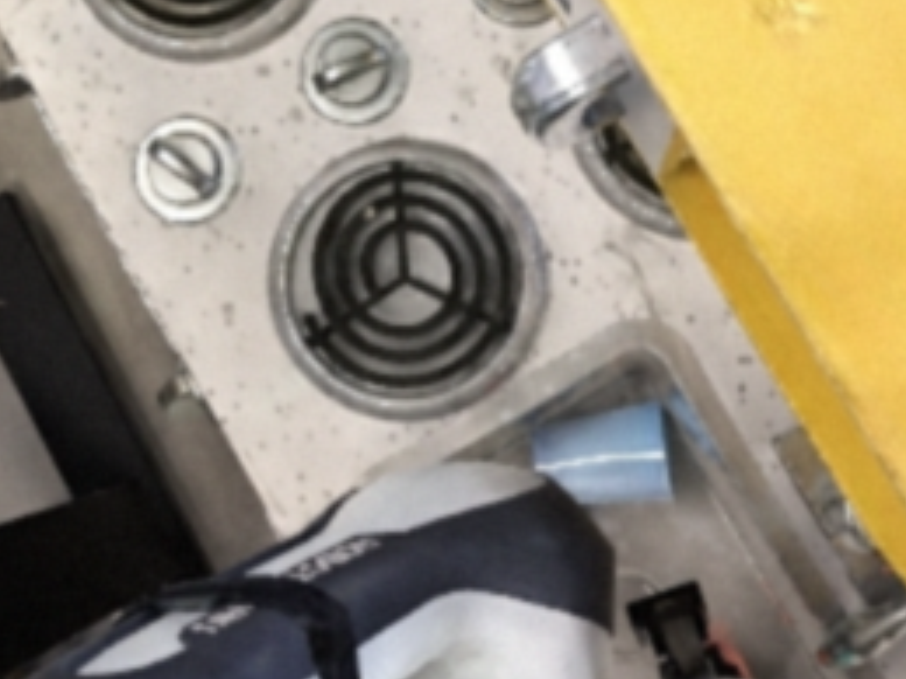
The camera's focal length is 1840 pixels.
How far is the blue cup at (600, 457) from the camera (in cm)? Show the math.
Actual size ~ 4.2 cm
Opposite edges: (595, 416), (607, 503)
Apparent size = sqrt((607 - 595)**2 + (503 - 416)**2) = 88 px
Distance = focal length * actual size / apparent size = 1840 * 4.2 / 88 = 87.8 cm
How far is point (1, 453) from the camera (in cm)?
144.9
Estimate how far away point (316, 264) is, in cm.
87.3
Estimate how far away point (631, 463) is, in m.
0.891
